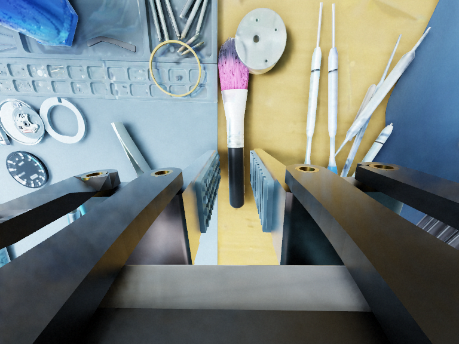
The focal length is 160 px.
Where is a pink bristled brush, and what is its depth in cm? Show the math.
Pixel: (235, 76)
Edges: (231, 37), (244, 201)
Span in pixels = sqrt((244 - 231)^2 + (201 - 37)^2) = 165 px
Real span ≈ 10.7 cm
Depth = focal length * real span / span in pixels = 160 * 10.7 / 165 = 10.4 cm
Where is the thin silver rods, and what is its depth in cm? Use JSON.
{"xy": [167, 2], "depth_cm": 9.0}
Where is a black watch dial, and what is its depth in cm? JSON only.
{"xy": [36, 175], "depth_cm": 12.9}
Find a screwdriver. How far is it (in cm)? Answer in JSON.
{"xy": [333, 88], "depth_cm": 10.0}
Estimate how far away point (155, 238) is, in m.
0.045
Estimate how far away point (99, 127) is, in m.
0.117
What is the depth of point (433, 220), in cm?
12.8
